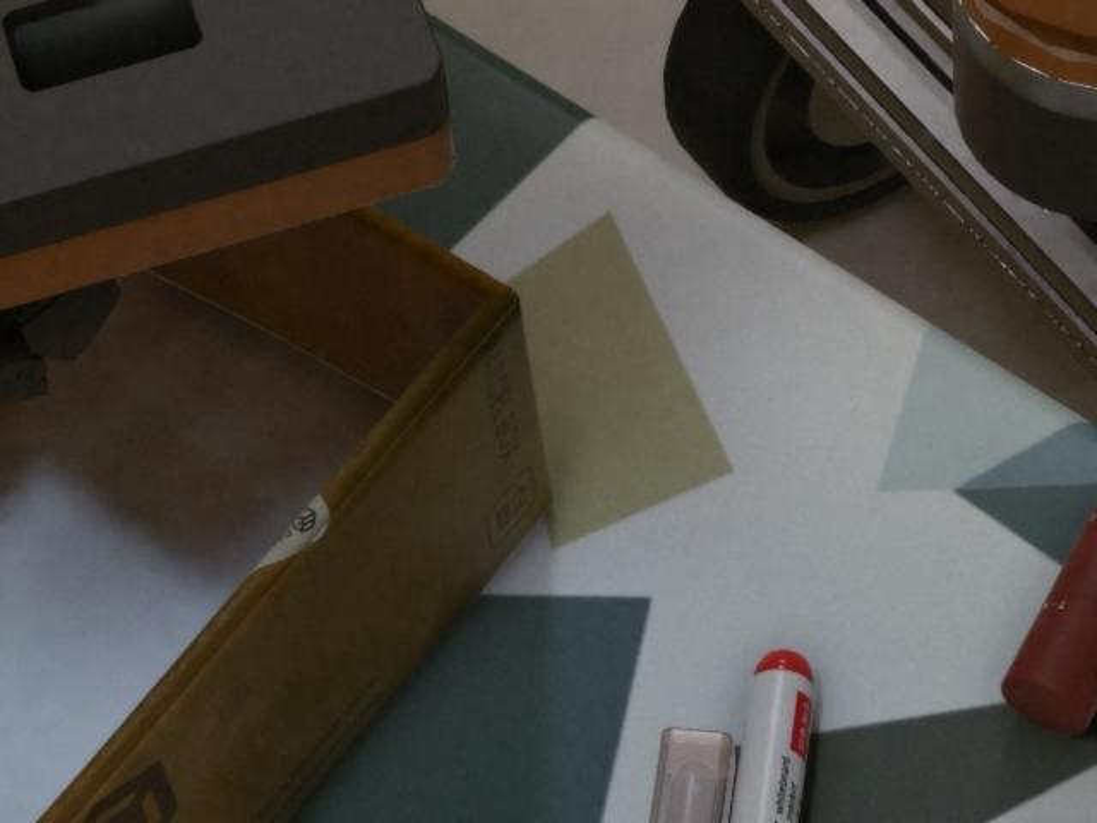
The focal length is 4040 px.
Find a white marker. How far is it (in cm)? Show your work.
Location: (792, 695)
Opposite edges: (742, 733), (809, 742)
Size in the image = √((809 - 742)² + (742 - 733)²) = 68 px
Actual size ≈ 1.6 cm
Distance from the camera = focal length × actual size / size in the image = 4040 × 1.6 / 68 = 95.1 cm
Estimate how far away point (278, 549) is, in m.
0.908
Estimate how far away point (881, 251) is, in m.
1.636
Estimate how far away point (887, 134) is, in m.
1.331
